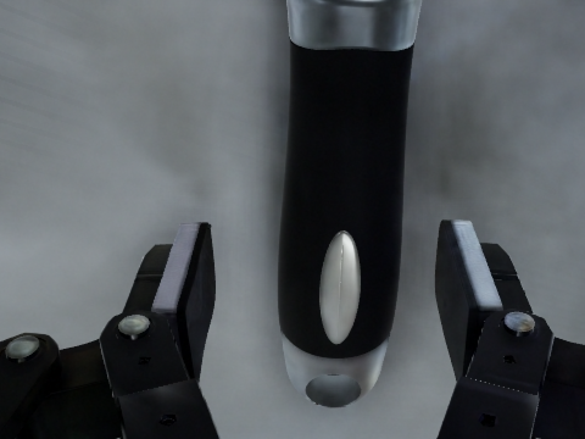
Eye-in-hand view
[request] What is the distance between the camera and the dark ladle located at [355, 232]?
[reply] Depth: 16.3 cm.
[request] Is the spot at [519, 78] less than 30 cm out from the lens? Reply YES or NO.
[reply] YES
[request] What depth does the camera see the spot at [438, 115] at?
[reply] It's 17.8 cm away.
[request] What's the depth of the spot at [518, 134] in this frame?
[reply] Close to 18.0 cm.
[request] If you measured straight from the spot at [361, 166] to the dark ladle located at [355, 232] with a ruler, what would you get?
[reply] My estimate is 1.7 cm.
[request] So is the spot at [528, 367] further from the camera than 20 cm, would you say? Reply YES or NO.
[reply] NO
